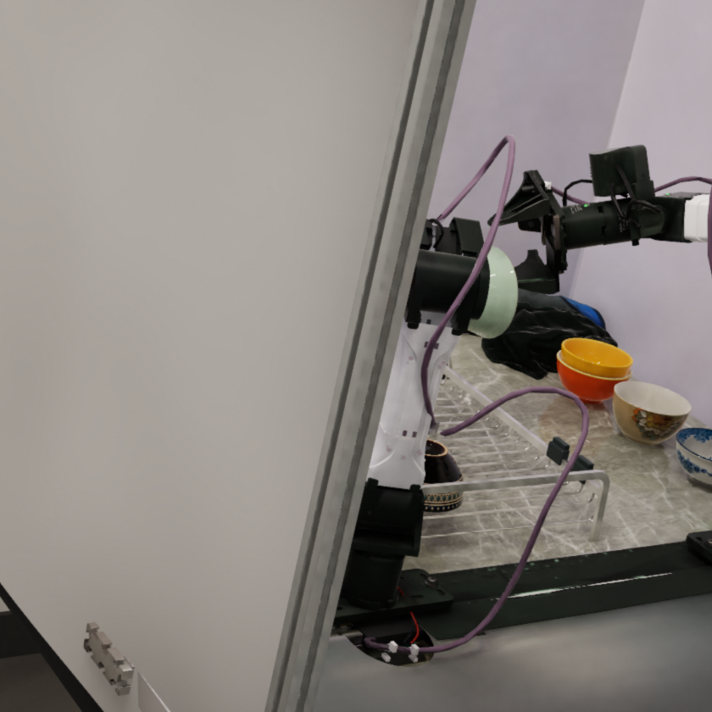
<question>Measure the straight-line distance from the yellow bowl at (x=575, y=348) to the beige bowl at (x=651, y=412). Report lengths in metres. Number only.</question>
<answer>0.23</answer>
<question>Work out how far the silver dish rack at (x=557, y=455) is from the camera's viewpoint. Report lengths in metres. Number only.</question>
<answer>2.20</answer>
<question>Who's closer to the camera, the spot at (x=13, y=225) or the yellow bowl at (x=575, y=348)?</question>
<answer>spot at (x=13, y=225)</answer>
<question>Would you say the spot at (x=629, y=4) or the spot at (x=194, y=470) is farther from the camera?</question>
<answer>spot at (x=629, y=4)</answer>
<question>How far is the beige bowl at (x=651, y=412) from where the picture was taken? Report lengths in metres. Number only.</question>
<answer>2.44</answer>
<question>is the spot at (x=186, y=709) further away than 0.7 m from cam
Answer yes or no.</question>
<answer>yes</answer>
<question>Can you estimate how far the spot at (x=2, y=381) is from the silver dish rack at (x=557, y=455)? Report lengths in metres. Number only.</question>
<answer>0.72</answer>
<question>Depth estimate for the spot at (x=515, y=609), please. Report lengths in metres. Number only.</question>
<answer>1.94</answer>
